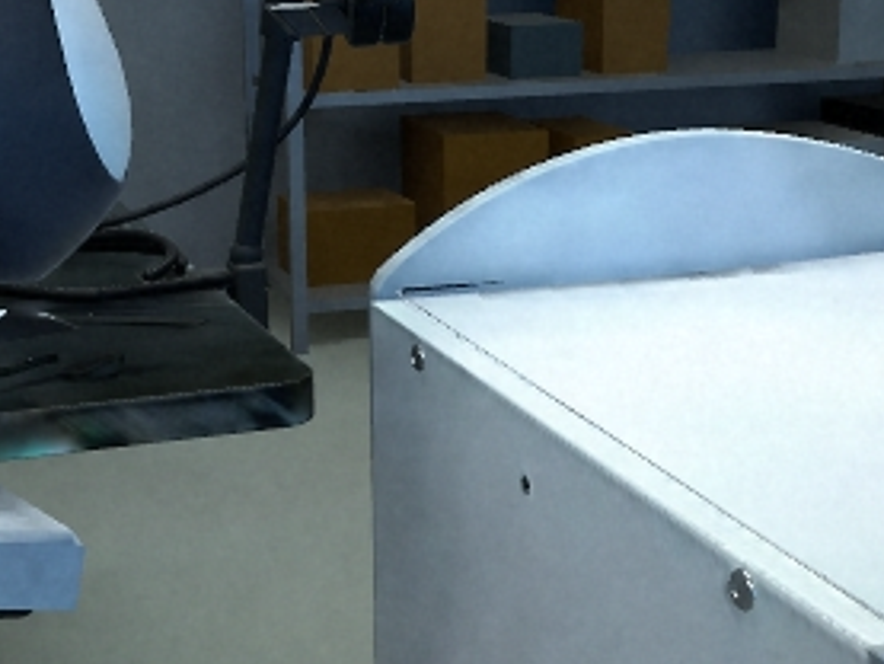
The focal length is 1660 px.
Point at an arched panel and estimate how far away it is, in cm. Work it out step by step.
Position in the image: (764, 218)
Endpoints: (650, 134), (670, 274)
Size in the image = √((670 - 650)² + (274 - 134)²) = 141 px
Physical size ≈ 5.3 cm
Depth = focal length × physical size / size in the image = 1660 × 5.3 / 141 = 62.4 cm
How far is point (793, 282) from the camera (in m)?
0.599
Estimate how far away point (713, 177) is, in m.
0.611
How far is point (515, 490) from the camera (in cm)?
46.9
